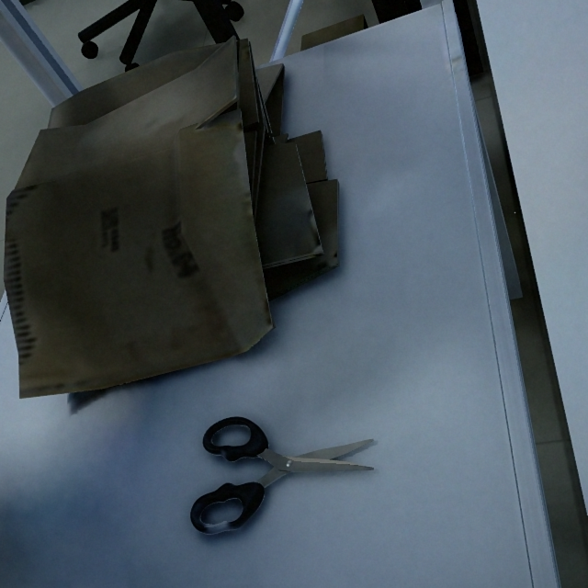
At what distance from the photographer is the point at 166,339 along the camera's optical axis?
1.847 feet

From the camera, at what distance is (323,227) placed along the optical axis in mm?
583

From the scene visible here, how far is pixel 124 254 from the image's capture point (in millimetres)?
572

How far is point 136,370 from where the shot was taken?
0.57m

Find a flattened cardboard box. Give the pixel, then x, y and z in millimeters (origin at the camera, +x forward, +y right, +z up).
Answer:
[173,280], at (561, -98, 11)

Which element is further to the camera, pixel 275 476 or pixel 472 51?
pixel 472 51

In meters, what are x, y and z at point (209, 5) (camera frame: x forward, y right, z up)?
(1.380, -0.169, 0.574)

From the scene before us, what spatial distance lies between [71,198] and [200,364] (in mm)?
192

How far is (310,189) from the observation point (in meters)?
0.62

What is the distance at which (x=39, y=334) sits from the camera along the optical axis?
0.58m

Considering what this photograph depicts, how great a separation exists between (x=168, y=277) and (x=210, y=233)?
52 millimetres

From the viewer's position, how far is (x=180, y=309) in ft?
1.83

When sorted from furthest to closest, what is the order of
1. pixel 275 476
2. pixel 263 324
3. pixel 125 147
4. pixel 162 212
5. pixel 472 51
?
1. pixel 472 51
2. pixel 125 147
3. pixel 162 212
4. pixel 263 324
5. pixel 275 476

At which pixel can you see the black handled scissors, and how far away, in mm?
(252,499), 456 mm

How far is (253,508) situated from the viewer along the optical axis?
1.487ft

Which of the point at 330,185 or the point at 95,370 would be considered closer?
the point at 95,370

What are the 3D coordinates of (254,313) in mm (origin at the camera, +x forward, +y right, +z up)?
(534, -30, -15)

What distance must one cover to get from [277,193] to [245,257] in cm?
7.9

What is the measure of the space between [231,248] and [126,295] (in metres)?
0.10
